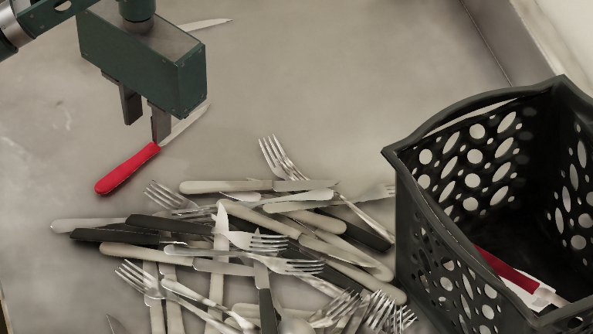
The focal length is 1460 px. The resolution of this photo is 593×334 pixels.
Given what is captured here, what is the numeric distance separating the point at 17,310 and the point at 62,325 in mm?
52

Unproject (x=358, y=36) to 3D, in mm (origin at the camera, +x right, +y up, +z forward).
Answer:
(79, 166, 1870)

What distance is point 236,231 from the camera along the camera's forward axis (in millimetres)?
1606

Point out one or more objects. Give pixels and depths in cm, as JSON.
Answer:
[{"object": "black handled utensil", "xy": [142, 219], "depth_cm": 161.3}, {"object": "beige handled knife", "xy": [175, 307], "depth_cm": 155.2}, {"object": "red handled knife", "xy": [148, 152], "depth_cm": 170.0}, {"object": "silver fork", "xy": [318, 322], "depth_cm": 154.2}, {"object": "black perforated basket", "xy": [513, 223], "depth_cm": 166.5}]

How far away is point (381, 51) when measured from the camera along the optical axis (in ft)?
6.08

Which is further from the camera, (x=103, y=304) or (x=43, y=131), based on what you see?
(x=43, y=131)

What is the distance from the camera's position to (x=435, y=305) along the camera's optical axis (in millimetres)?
1577

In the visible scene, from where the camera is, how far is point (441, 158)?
1.55 m

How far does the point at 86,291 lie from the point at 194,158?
22.8cm

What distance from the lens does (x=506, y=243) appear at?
64.70 inches

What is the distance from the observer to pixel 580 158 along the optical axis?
5.510ft

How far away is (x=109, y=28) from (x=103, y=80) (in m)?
0.24

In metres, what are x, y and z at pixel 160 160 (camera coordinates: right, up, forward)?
(-0.158, 0.008, 1.703)

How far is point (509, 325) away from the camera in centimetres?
140.1

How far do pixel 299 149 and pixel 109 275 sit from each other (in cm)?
28.7

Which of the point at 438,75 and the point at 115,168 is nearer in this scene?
the point at 115,168

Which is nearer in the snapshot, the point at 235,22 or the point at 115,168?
the point at 115,168

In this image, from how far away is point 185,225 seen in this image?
1.61m
